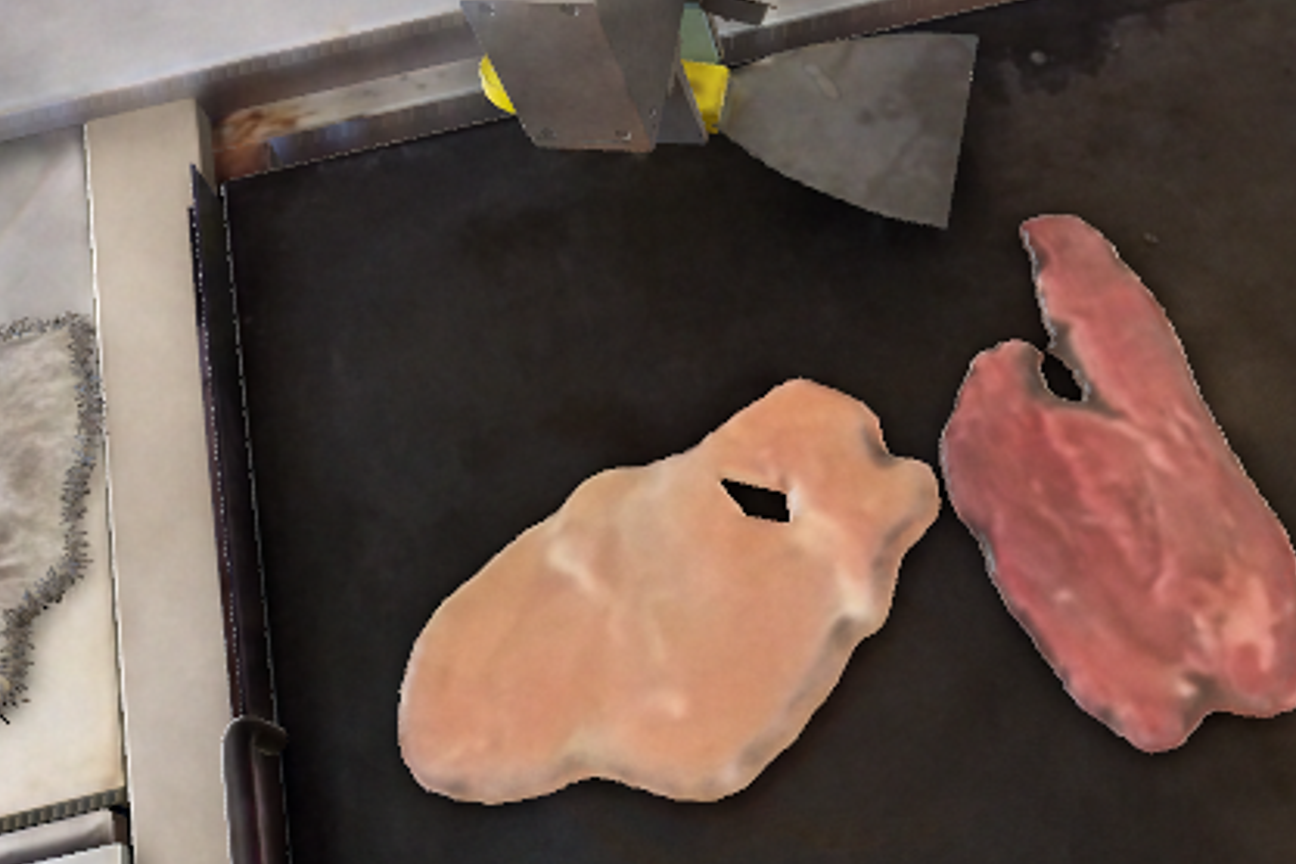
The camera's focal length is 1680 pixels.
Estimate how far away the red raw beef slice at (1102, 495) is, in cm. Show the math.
Physical size ≈ 10.2 cm
Opposite edges: (985, 561), (1220, 430)
Apparent size = √((1220 - 985)² + (561 - 430)²) = 269 px
Distance from the camera = focal length × physical size / apparent size = 1680 × 10.2 / 269 = 63.7 cm
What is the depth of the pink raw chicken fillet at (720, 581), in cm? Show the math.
Physical size ≈ 19.5 cm
Opposite edges: (474, 801), (882, 438)
Apparent size = √((882 - 474)² + (801 - 438)²) = 546 px
Distance from the camera = focal length × physical size / apparent size = 1680 × 19.5 / 546 = 60.0 cm
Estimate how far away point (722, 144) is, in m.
0.701
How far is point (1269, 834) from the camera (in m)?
0.564
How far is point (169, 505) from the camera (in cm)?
64.5
